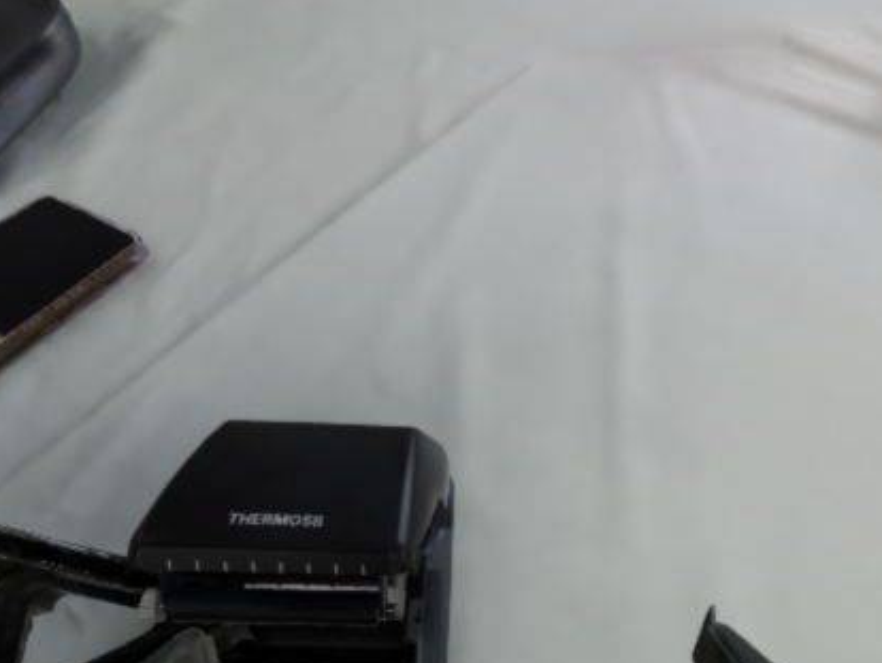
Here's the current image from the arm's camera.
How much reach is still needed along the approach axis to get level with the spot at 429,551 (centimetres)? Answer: Roughly 7.1 centimetres
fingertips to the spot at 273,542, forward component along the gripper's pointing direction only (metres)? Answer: Roughly 0.034 metres
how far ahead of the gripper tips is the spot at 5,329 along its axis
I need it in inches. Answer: Roughly 7.3 inches
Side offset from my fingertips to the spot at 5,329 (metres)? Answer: 0.240 metres left
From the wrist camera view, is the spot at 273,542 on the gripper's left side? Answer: Yes
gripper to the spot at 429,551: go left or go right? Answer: Left
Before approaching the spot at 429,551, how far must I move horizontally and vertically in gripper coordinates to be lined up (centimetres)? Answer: 1.6 centimetres left; 4.4 centimetres down
